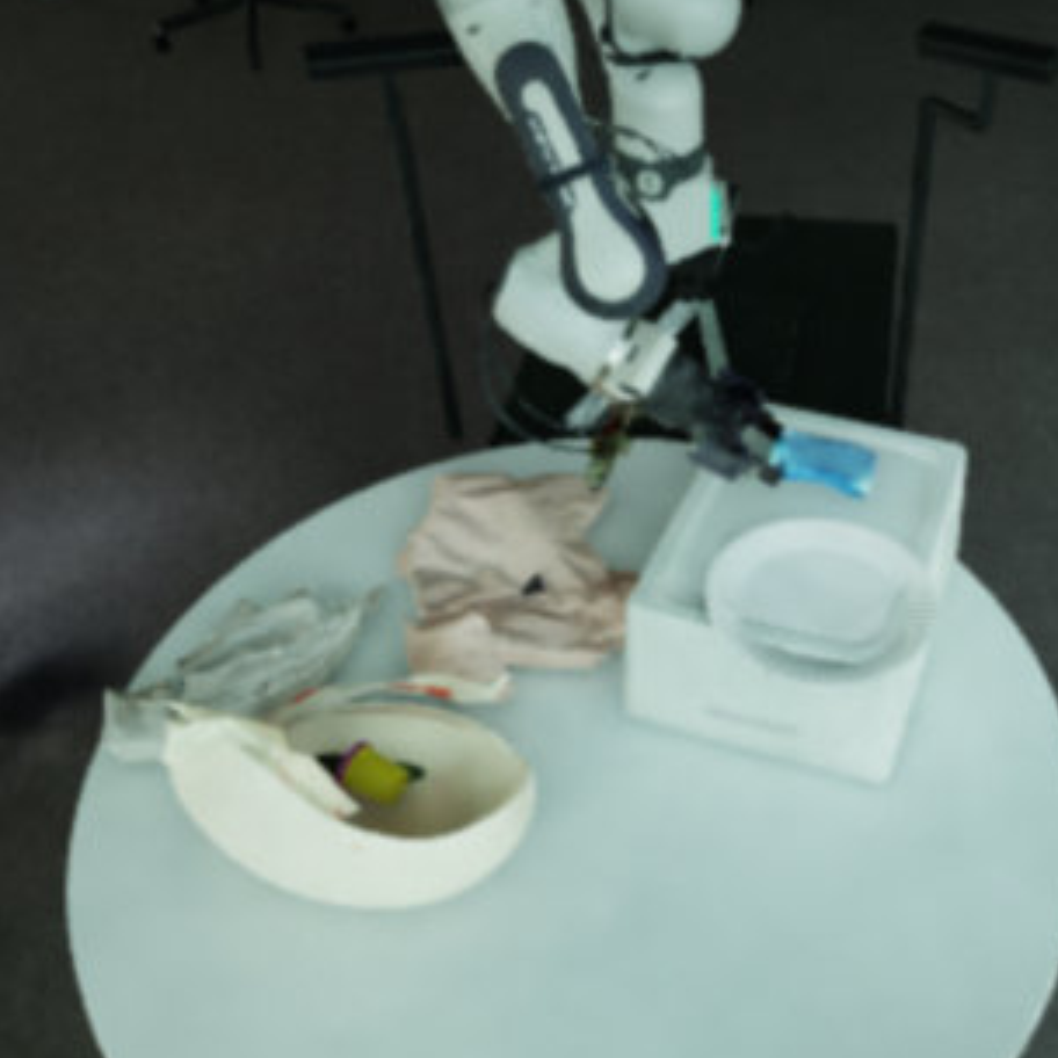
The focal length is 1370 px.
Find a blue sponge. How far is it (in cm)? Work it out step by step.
Position in the image: (857, 478)
Endpoints: (772, 449), (873, 475)
Size in the image = √((873 - 772)² + (475 - 449)²) = 104 px
Real size ≈ 11.1 cm
Distance from the camera = focal length · real size / size in the image = 1370 · 11.1 / 104 = 146.2 cm
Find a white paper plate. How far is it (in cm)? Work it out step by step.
Position in the image: (850, 562)
Endpoints: (706, 603), (939, 603)
Size in the image = 939 - 706 = 233 px
Real size ≈ 22.6 cm
Distance from the camera = focal length · real size / size in the image = 1370 · 22.6 / 233 = 132.9 cm
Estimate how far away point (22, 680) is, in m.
2.446
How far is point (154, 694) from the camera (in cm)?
139.4
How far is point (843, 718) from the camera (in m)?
1.324
